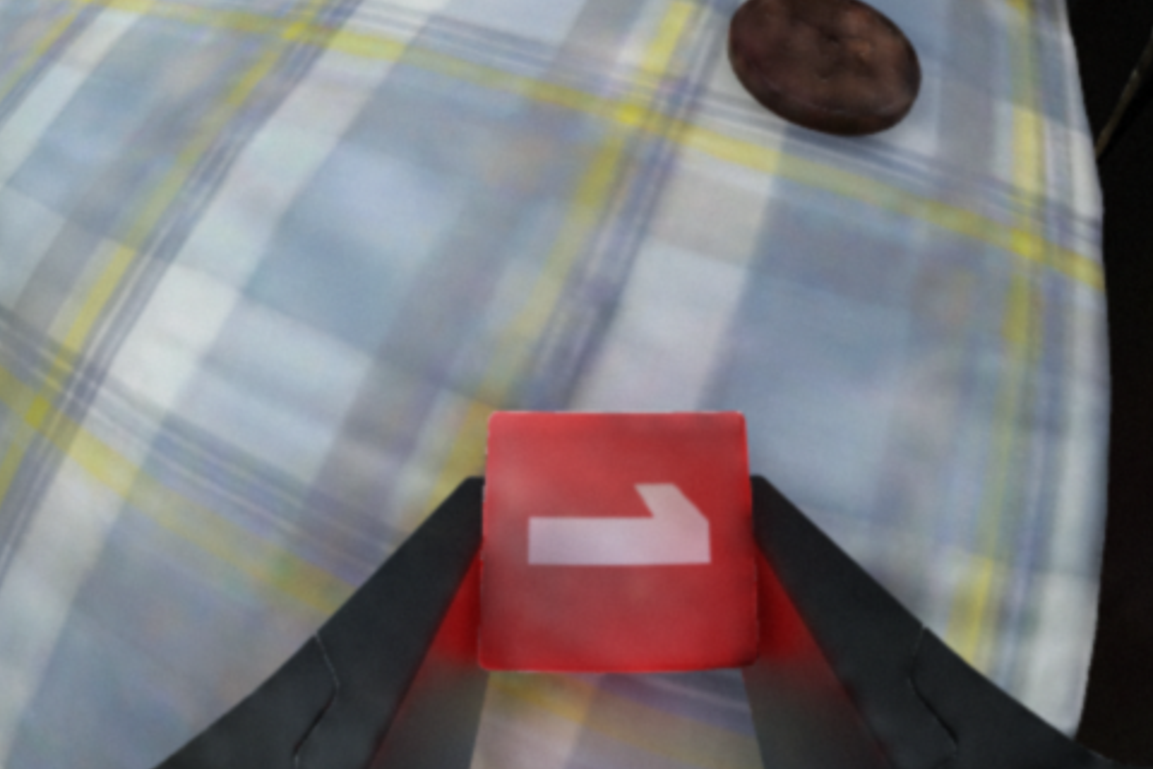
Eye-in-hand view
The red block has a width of 3 cm.
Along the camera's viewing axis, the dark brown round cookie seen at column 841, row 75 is 15 cm out.
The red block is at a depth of 8 cm.
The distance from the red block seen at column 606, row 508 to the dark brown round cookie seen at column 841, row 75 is 11 cm.
